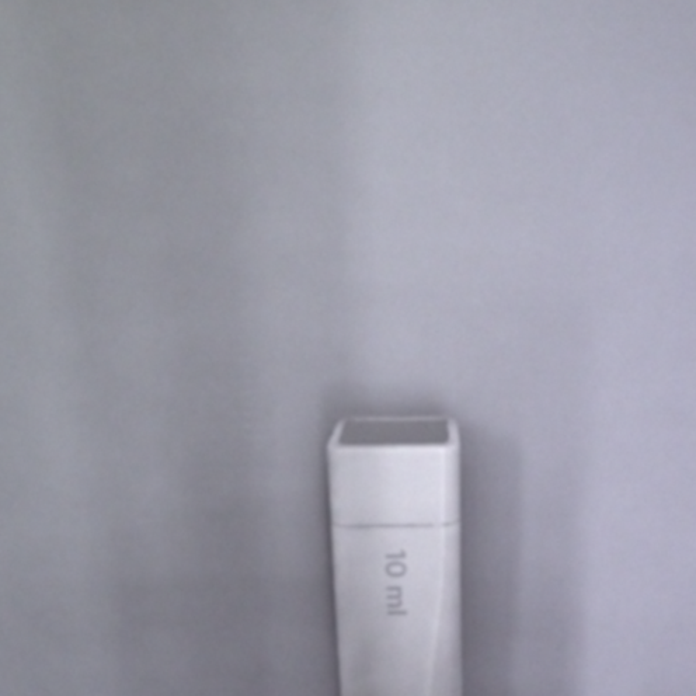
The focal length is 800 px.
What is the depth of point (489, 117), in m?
0.120
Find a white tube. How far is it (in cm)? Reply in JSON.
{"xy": [399, 561], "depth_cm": 12.0}
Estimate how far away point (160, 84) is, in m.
0.119
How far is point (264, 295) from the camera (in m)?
0.129
